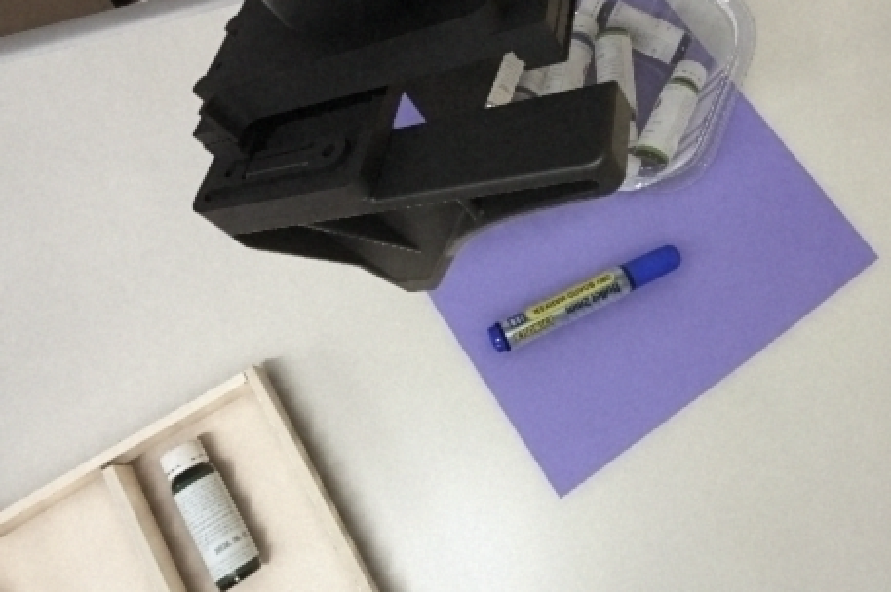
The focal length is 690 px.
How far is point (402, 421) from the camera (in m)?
0.41
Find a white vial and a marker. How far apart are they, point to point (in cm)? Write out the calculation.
White vial: at (203, 513), depth: about 36.2 cm
Marker: at (511, 332), depth: about 40.4 cm
Offset across the image: about 18.6 cm
Depth offset = 40.4 - 36.2 = 4.2 cm
Distance = sqrt(offset across the image^2 + depth offset^2) = sqrt(18.6^2 + 4.2^2) = 19.1 cm
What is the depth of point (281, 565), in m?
0.38
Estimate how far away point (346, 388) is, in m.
0.41
